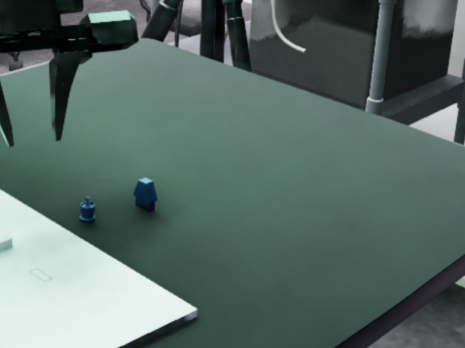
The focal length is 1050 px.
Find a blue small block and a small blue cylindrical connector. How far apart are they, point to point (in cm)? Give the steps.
Blue small block: pixel (144, 200), depth ~ 92.2 cm
Small blue cylindrical connector: pixel (86, 211), depth ~ 89.2 cm
Difference in the image plane ~ 4.6 cm
Depth difference = 92.2 - 89.2 = 3.0 cm
Straight-line distance = sqrt(difference in the image plane**2 + depth difference**2) = sqrt(4.6**2 + 3.0**2) = 5.5 cm
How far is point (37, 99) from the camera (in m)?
1.155
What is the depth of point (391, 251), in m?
0.887
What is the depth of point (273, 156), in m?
1.053
